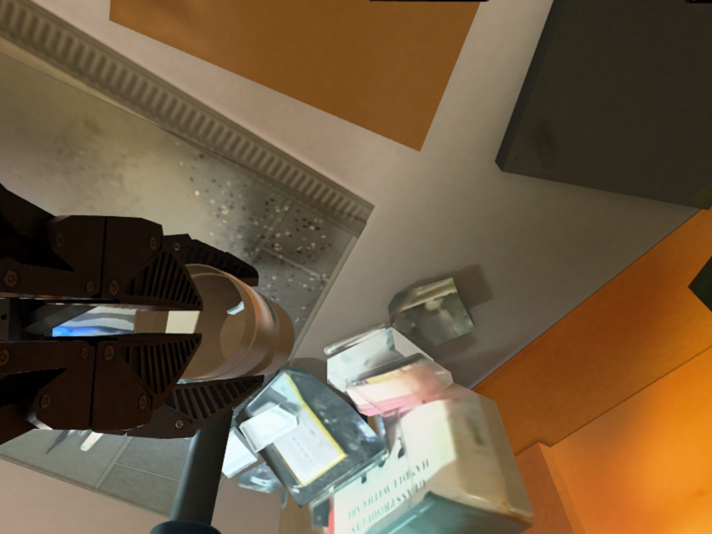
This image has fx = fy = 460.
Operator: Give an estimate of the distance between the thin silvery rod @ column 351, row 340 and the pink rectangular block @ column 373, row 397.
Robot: 5.5 cm.
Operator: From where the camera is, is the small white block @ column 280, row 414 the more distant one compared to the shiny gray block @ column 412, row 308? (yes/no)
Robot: Yes.
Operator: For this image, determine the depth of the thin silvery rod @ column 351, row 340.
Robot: 42.2 cm.
